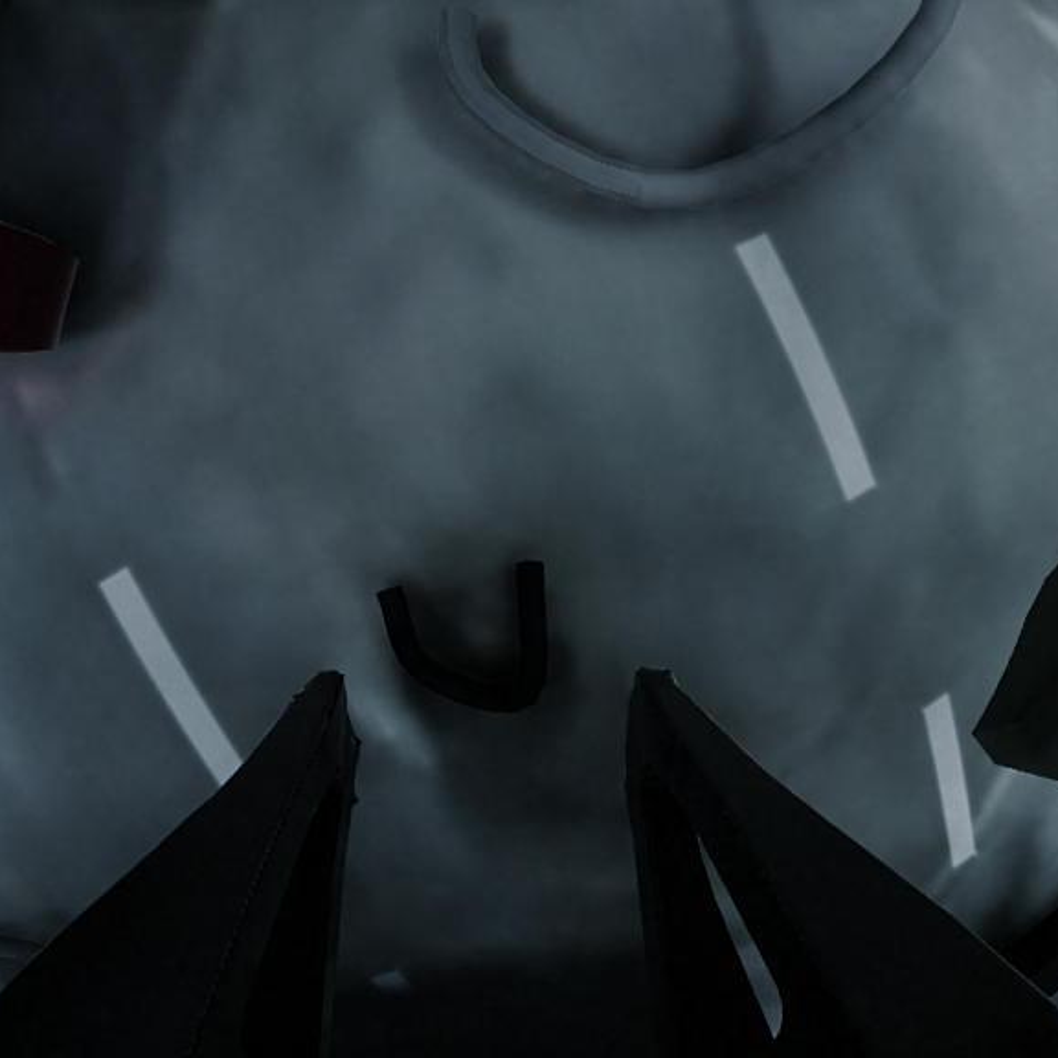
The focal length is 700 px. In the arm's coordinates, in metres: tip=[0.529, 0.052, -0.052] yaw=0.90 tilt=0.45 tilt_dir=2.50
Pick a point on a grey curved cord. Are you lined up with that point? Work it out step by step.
Grey curved cord: pixel (742, 179)
Spot straight below the gripper: (486, 660)
Error right in the picture: about 0.038 m
Error up in the picture: about 0.080 m
Picture right, in the arm's axes = (cos(yaw), sin(yaw)) = (cos(0.90), sin(0.90)) = (0.622, 0.783)
Picture up, in the arm's axes = (-sin(yaw), cos(yaw)) = (-0.783, 0.622)
Move = error right * picture right + error up * picture up = 0.038 * (0.622, 0.783) + 0.080 * (-0.783, 0.622) = (-0.039, 0.080) m
Target = tip + move = (0.529, 0.052) + (-0.039, 0.080) = (0.490, 0.132) m
Distance to move = sqrt((-0.039)^2 + 0.080^2) = 0.089 m
Lined up (within 0.02 m)? 0.089 >= 0.02, so no
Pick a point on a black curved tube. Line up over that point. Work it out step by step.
Black curved tube: pixel (533, 597)
Spot straight below the gripper: (486, 660)
Error right in the picture: about 0.007 m
Error up in the picture: about 0.013 m
Picture right, in the arm's axes = (cos(yaw), sin(yaw)) = (cos(0.90), sin(0.90)) = (0.622, 0.783)
Picture up, in the arm's axes = (-sin(yaw), cos(yaw)) = (-0.783, 0.622)
Move = error right * picture right + error up * picture up = 0.007 * (0.622, 0.783) + 0.013 * (-0.783, 0.622) = (-0.006, 0.014) m
Target = tip + move = (0.529, 0.052) + (-0.006, 0.014) = (0.523, 0.066) m
Distance to move = sqrt((-0.006)^2 + 0.014^2) = 0.015 m
Lined up before the move (within 0.02 m)? 0.015 < 0.02, so yes
